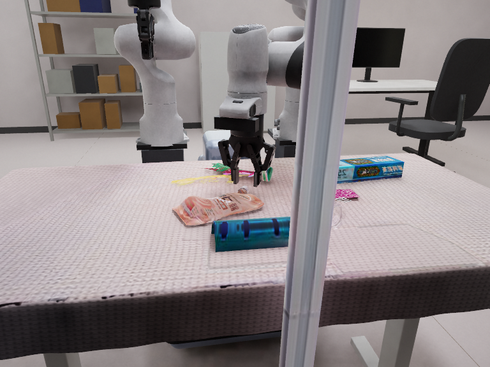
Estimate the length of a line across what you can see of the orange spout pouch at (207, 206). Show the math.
Real size ~ 18.6 cm
Edges: (177, 213), (257, 197)
Apparent size = sqrt((257 - 177)**2 + (213 - 197)**2) = 82 px
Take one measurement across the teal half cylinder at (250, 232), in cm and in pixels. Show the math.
Real size ~ 5.6 cm
Edges: (250, 218), (252, 249)
Apparent size = sqrt((252 - 250)**2 + (249 - 218)**2) = 31 px
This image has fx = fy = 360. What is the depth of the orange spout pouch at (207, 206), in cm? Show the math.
Distance = focal length * real size / apparent size = 360 * 18.6 / 82 = 81.7 cm
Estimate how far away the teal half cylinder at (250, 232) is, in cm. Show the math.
Distance = focal length * real size / apparent size = 360 * 5.6 / 31 = 65.0 cm
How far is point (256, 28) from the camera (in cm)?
71.1
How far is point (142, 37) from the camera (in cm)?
80.3
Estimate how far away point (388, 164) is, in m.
0.960
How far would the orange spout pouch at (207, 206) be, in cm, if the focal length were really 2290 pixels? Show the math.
Distance = focal length * real size / apparent size = 2290 * 18.6 / 82 = 519.4 cm
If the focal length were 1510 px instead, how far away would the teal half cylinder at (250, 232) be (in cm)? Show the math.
Distance = focal length * real size / apparent size = 1510 * 5.6 / 31 = 272.8 cm
